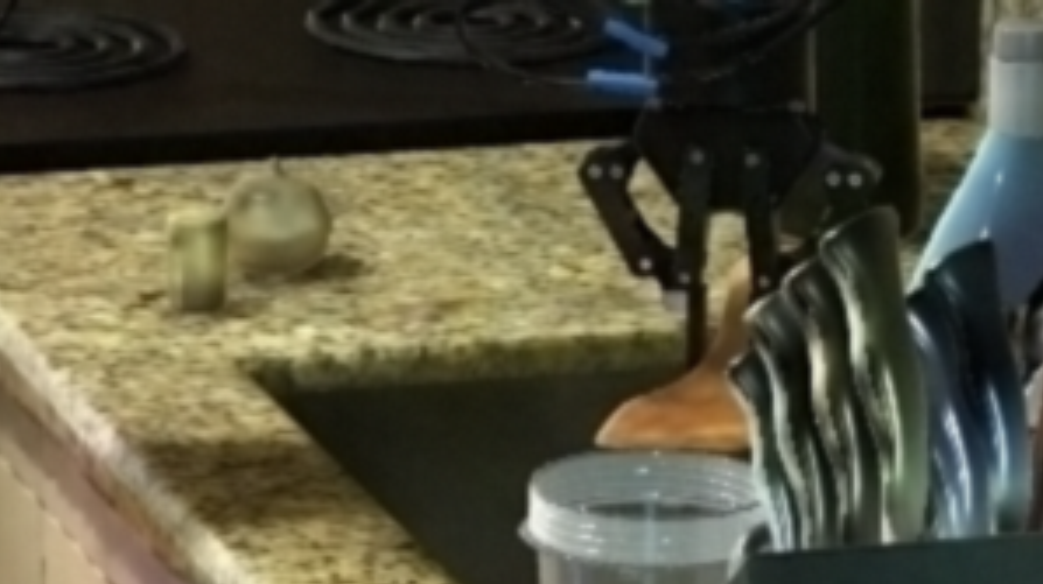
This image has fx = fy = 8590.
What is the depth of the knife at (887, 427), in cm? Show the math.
Actual size ≈ 12.5 cm
Edges: (856, 217), (905, 541)
Size in pixels = √((905 - 856)² + (541 - 217)²) = 328 px
Depth = focal length × actual size / size in pixels = 8590 × 12.5 / 328 = 327.4 cm
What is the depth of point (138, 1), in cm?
480.6
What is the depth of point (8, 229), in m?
4.37
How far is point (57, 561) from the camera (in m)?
4.26
